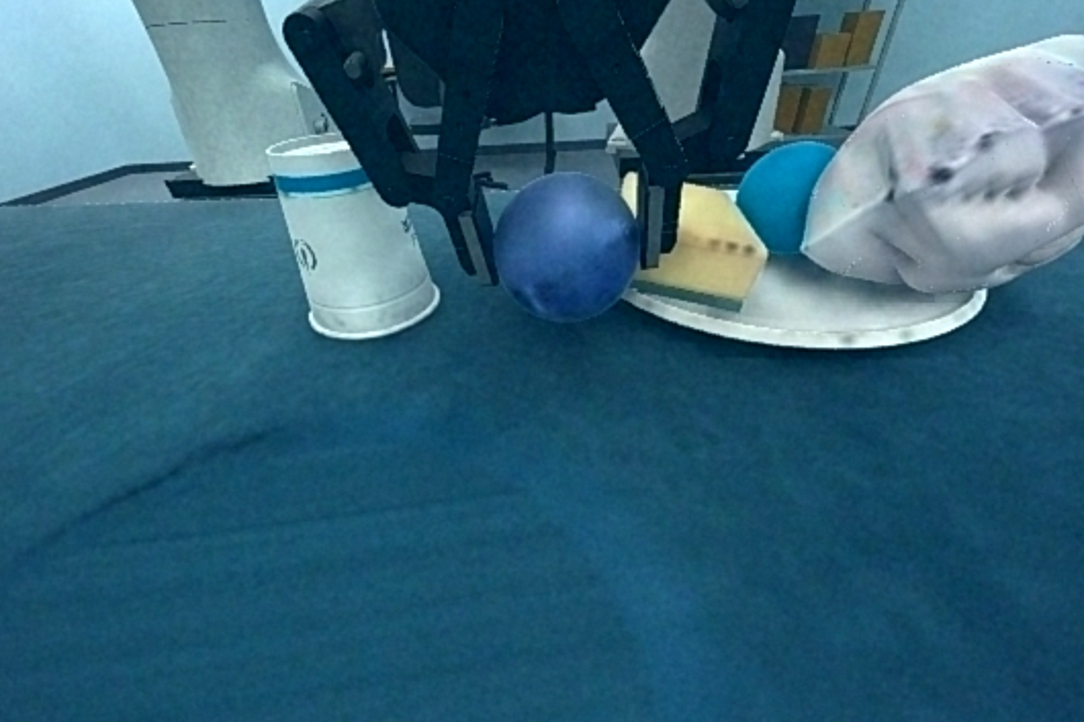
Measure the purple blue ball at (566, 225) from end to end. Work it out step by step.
Actual span ~ 5.8 cm
Opposite edges: (566, 171), (566, 322)
Span in pixels = 322 - 171 = 151 px
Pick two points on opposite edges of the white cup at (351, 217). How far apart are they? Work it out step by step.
Actual span ~ 10.9 cm
Opposite edges: (330, 133), (382, 337)
Span in pixels = sqrt((382 - 330)**2 + (337 - 133)**2) = 211 px
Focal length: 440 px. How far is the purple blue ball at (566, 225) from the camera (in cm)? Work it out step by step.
Distance = focal length * actual span / span in pixels = 440 * 5.8 / 151 = 16.9 cm
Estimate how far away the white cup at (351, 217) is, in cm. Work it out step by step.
Distance = focal length * actual span / span in pixels = 440 * 10.9 / 211 = 22.7 cm
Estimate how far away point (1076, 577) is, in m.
0.12
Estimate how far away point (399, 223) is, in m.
0.22
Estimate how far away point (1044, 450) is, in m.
0.15
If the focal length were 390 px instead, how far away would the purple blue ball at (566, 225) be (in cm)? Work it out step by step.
Distance = focal length * actual span / span in pixels = 390 * 5.8 / 151 = 15.0 cm
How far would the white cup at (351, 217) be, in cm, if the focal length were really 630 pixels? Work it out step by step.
Distance = focal length * actual span / span in pixels = 630 * 10.9 / 211 = 32.5 cm
